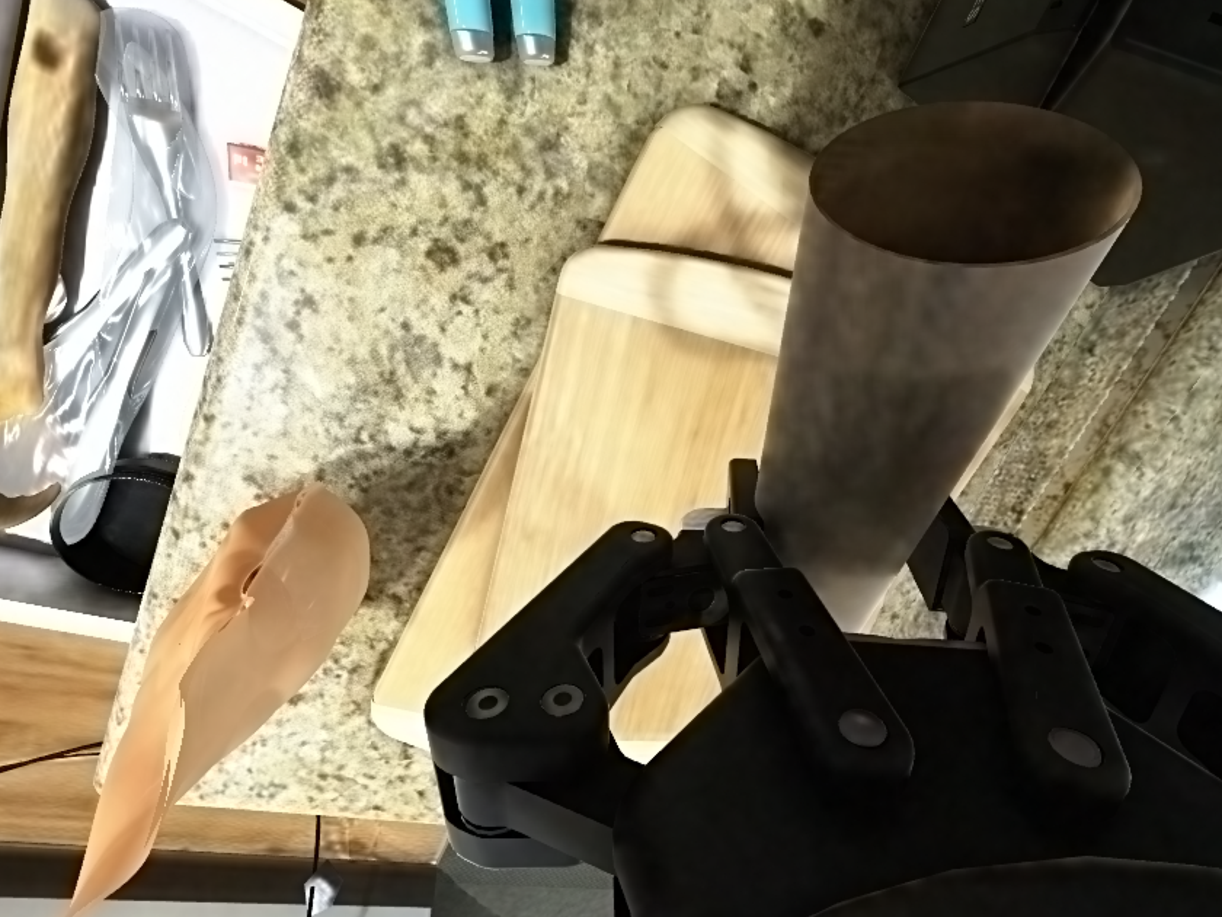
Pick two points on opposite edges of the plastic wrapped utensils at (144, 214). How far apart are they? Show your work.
Physical size ~ 27.7 cm
Endpoints: (69, 490), (187, 60)
Size in the image = sqrt((187 - 69)**2 + (490 - 60)**2) = 446 px
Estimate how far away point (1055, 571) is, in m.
0.125
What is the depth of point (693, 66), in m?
0.310
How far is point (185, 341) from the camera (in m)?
0.391
